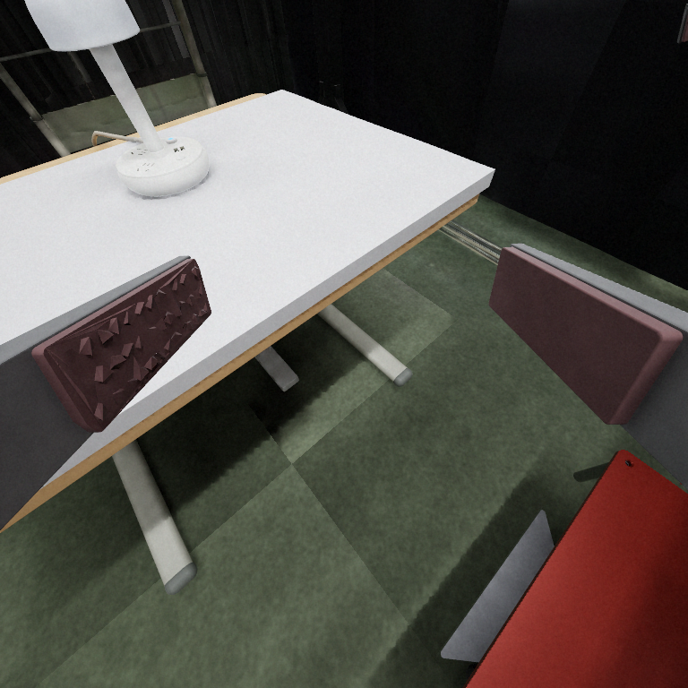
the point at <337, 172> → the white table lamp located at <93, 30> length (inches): 10.5
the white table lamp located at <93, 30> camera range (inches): 10.8
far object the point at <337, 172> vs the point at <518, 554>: point at <518, 554>
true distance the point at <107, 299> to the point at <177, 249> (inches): 12.4
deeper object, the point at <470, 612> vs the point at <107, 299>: point at <470, 612>
